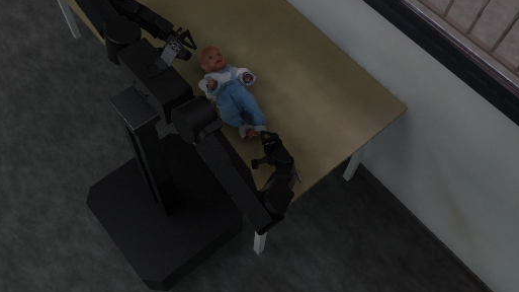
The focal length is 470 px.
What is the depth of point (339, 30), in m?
2.097
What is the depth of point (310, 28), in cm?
218.9
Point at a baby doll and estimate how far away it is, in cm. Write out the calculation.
Position in the image: (229, 93)
Edges: (215, 102), (253, 75)
Size in pixels = sqrt((253 - 215)^2 + (102 - 75)^2) = 47 px
Physical size: about 18.9 cm
Depth = focal length * physical size / size in pixels = 470 * 18.9 / 47 = 189.0 cm
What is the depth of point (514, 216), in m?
1.890
